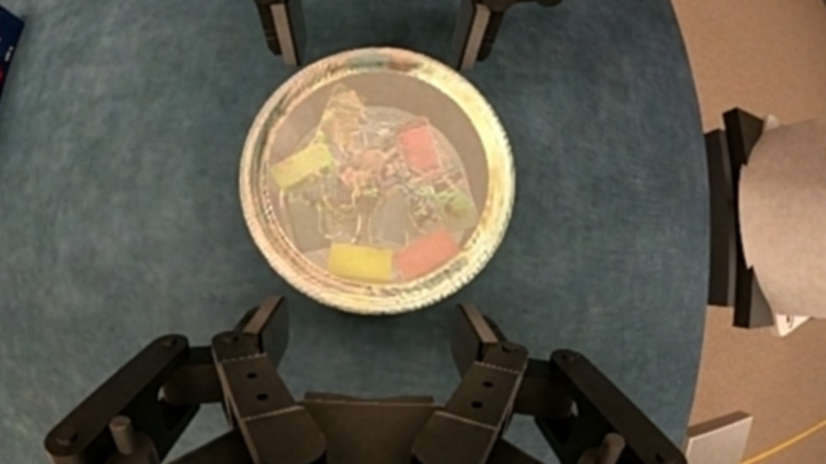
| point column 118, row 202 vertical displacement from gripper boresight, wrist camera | up: 5 cm |
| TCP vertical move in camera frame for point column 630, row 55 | up |
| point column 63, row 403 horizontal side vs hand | left |
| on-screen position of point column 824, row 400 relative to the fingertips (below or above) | below |
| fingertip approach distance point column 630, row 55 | 9 cm |
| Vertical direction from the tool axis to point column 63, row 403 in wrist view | down |
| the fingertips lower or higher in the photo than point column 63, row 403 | higher |
